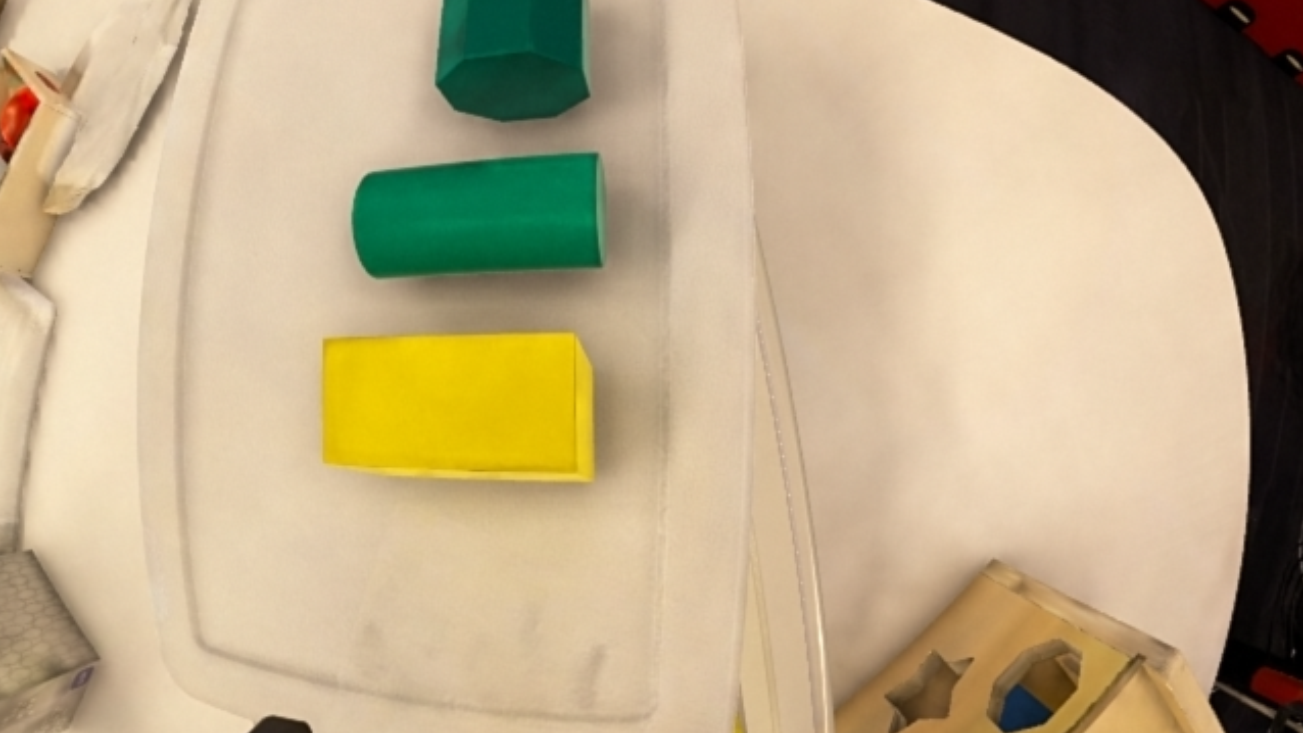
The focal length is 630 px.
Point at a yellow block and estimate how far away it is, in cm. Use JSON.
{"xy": [456, 423], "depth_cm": 13.1}
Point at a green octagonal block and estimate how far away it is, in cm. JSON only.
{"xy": [495, 21], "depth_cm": 13.1}
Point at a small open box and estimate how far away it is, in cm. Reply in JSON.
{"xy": [7, 217], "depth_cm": 28.3}
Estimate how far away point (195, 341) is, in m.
0.172
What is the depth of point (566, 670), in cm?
15.6
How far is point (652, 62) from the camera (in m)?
0.167
